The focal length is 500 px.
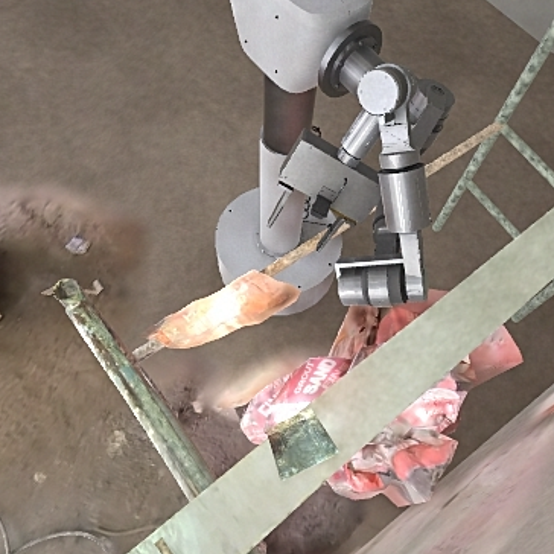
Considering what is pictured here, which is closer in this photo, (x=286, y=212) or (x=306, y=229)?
(x=286, y=212)

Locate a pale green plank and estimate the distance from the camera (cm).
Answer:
(373, 402), 85.4 cm

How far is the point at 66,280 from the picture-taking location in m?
0.97

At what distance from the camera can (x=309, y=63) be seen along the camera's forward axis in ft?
3.61

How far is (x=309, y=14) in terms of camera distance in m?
1.01

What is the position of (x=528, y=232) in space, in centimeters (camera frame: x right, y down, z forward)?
(53.6, -9.7, 101.5)

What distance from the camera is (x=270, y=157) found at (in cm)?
153.5

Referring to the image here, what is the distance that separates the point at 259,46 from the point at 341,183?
0.53m

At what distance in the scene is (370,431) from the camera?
833mm

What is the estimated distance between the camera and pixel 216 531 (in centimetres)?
76.4

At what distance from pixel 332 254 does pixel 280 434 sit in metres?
1.29

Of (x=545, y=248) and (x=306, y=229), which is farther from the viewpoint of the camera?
(x=306, y=229)

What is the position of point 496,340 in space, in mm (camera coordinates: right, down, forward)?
(764, 220, 1660)

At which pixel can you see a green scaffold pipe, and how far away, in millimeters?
(133,387), 907 millimeters

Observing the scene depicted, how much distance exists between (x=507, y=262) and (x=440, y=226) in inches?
57.60

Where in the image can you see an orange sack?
[244,300]

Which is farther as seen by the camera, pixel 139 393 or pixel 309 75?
pixel 309 75

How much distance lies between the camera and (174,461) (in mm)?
855

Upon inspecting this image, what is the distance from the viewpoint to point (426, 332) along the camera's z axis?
2.987 feet

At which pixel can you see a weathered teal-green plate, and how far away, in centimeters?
(314, 443), 82.1 centimeters

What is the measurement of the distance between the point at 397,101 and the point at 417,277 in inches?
10.77
